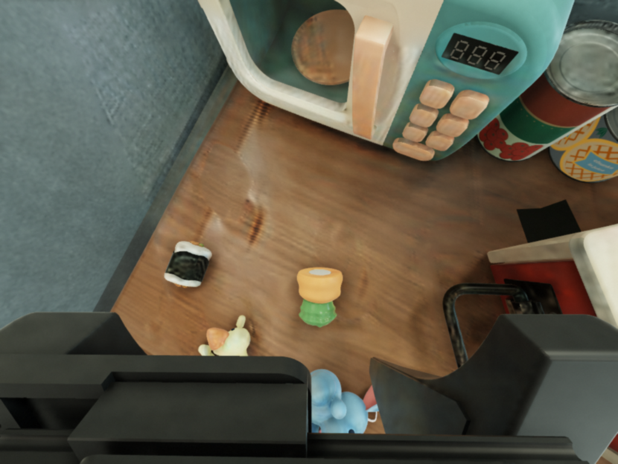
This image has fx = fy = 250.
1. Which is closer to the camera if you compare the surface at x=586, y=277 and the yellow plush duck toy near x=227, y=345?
surface at x=586, y=277
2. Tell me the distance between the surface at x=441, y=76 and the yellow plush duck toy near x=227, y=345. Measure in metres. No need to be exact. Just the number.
0.24
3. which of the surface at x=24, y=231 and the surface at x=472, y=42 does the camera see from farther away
surface at x=24, y=231
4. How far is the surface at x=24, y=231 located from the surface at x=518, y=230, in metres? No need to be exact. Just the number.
0.41
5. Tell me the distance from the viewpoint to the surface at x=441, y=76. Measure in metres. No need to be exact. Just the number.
0.15
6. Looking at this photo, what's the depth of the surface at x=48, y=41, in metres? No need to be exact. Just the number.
0.18
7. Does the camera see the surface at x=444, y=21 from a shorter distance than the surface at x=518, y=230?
Yep
